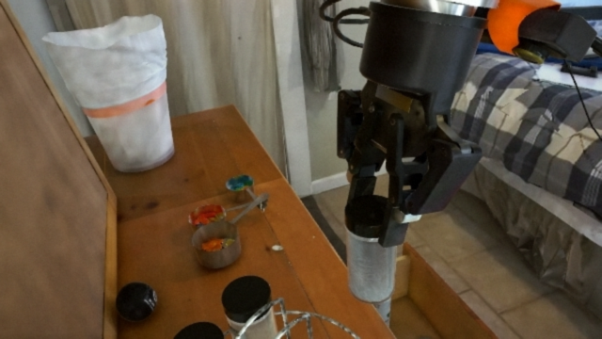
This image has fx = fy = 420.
How far back from the lens is the small black ball at x=132, y=304? Report lengths in m.
Answer:
0.627 m
Work out how far the wire spice rack at x=356, y=336 is from the camera's viewpoint. Report lengths in m.
Answer:
0.397 m
I need to know if the point at x=552, y=65 is closer than 1 m to the camera. (yes/no)
Answer:
no
